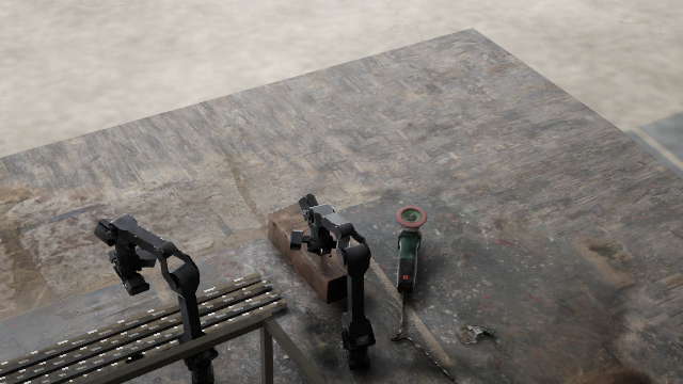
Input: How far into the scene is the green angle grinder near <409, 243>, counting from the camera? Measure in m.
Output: 3.48
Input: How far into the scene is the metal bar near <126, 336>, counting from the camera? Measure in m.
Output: 3.20
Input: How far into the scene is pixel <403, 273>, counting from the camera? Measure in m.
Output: 3.38
